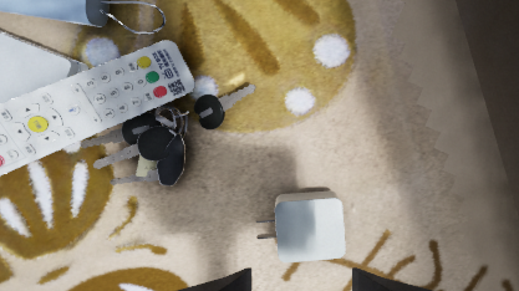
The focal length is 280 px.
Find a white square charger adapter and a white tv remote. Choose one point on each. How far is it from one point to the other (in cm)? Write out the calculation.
White square charger adapter: pixel (304, 236), depth ≈ 21.2 cm
White tv remote: pixel (41, 127), depth ≈ 19.5 cm
Offset in the image plane ≈ 19.8 cm
Depth offset = 21.2 - 19.5 = 1.7 cm
Distance = sqrt(offset in the image plane^2 + depth offset^2) = sqrt(19.8^2 + 1.7^2) = 19.9 cm
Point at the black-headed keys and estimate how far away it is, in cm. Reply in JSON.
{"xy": [158, 136], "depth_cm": 22.2}
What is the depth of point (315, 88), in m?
0.237
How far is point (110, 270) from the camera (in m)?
0.238
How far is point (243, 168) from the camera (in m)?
0.234
